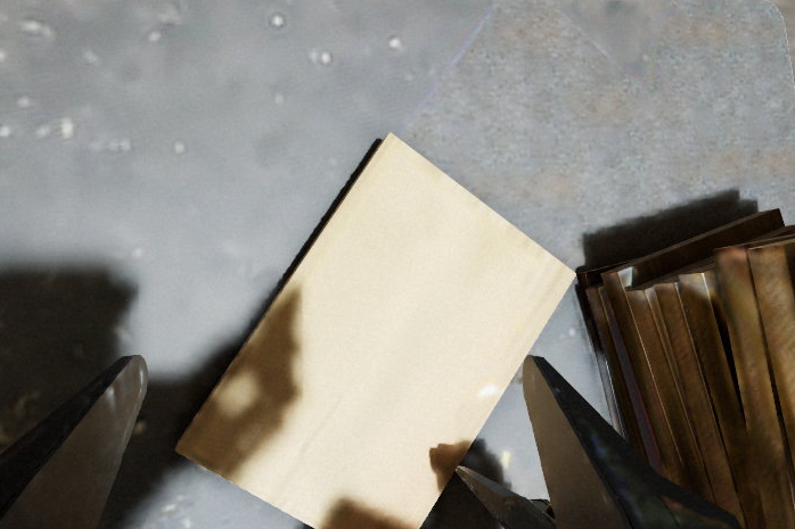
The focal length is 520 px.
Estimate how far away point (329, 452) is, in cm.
22.9
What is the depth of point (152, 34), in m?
0.239
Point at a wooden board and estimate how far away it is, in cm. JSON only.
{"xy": [355, 406], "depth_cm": 23.4}
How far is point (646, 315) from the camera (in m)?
0.248
